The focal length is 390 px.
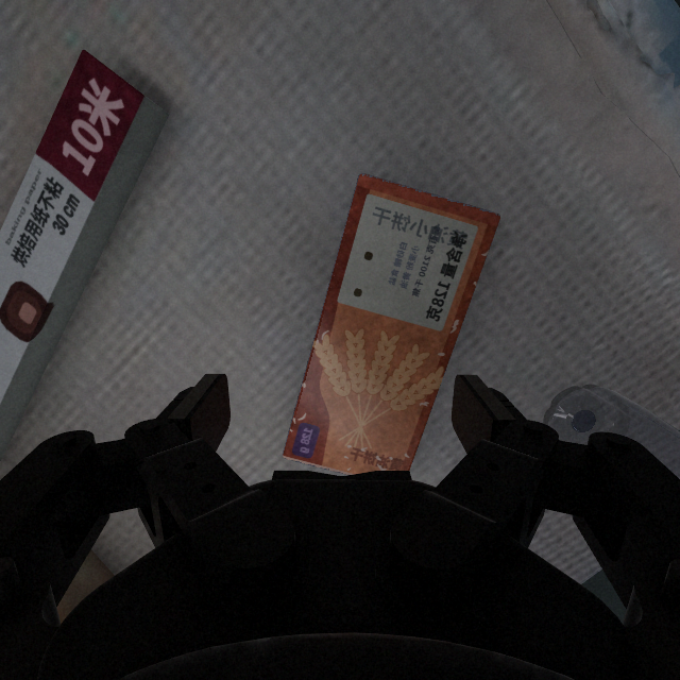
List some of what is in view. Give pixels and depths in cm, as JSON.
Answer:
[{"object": "long white box", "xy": [105, 153], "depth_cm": 24.6}, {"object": "biscuit box", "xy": [366, 345], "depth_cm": 26.2}]

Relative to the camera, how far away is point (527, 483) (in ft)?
0.260

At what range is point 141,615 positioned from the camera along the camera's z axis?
5.6 centimetres

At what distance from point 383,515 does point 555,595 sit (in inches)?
1.15

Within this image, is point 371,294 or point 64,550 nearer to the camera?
point 64,550

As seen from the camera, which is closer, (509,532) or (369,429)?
(509,532)

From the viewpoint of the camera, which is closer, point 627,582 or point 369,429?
point 627,582

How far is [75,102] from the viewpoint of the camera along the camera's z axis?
0.239 m

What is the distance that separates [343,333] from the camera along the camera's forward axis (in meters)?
0.260

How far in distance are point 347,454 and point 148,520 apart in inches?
7.59

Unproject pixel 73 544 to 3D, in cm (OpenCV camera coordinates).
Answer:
(-6.2, 4.8, 9.1)

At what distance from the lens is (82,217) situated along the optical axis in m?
0.255

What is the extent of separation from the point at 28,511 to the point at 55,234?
24.5cm

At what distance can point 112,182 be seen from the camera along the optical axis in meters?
0.257

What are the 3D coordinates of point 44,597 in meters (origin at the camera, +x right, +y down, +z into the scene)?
(-0.049, 0.043, 0.066)

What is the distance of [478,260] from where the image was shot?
248mm

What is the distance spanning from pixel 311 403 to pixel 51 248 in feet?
0.658

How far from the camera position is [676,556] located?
68 mm
